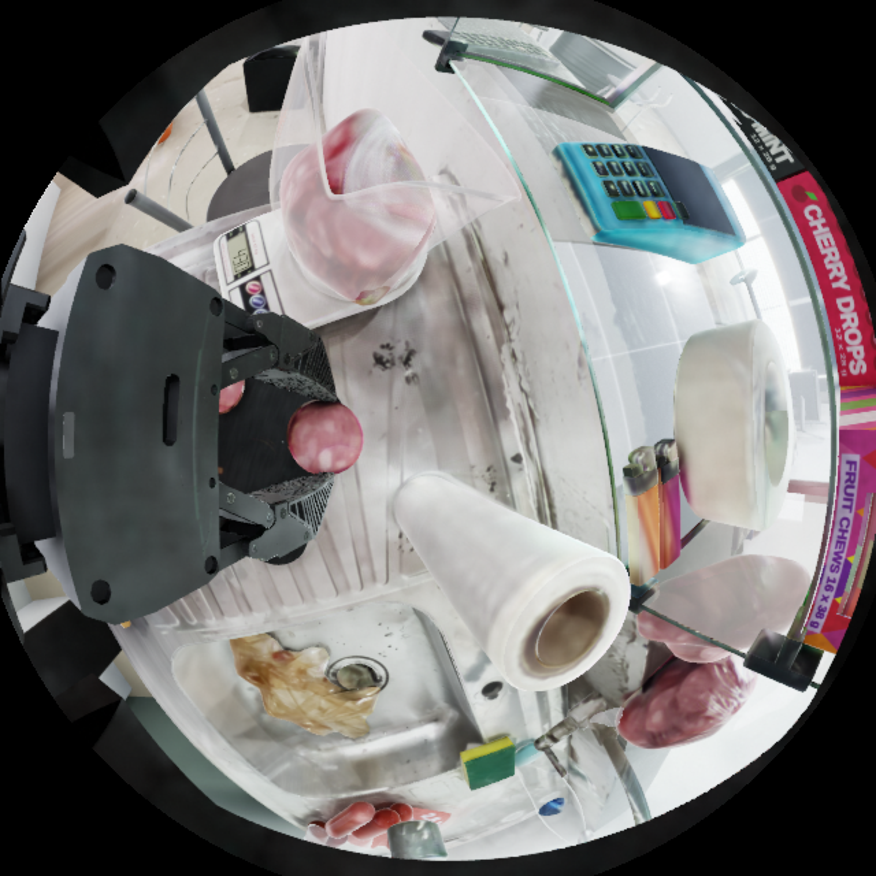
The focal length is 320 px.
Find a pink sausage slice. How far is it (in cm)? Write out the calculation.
Pixel: (333, 444)
Edge pixels: (322, 472), (327, 401)
Size in the image = √((327 - 322)² + (472 - 401)²) = 71 px
Actual size ≈ 4.5 cm
Distance from the camera = focal length × actual size / size in the image = 320 × 4.5 / 71 = 20.3 cm
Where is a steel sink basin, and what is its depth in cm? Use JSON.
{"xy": [285, 753], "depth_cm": 31.5}
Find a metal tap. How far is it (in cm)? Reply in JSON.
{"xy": [593, 706], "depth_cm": 23.8}
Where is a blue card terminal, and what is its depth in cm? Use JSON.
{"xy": [623, 201], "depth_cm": 12.6}
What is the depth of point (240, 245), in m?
0.225
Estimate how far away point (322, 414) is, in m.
0.192
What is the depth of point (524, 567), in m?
0.104
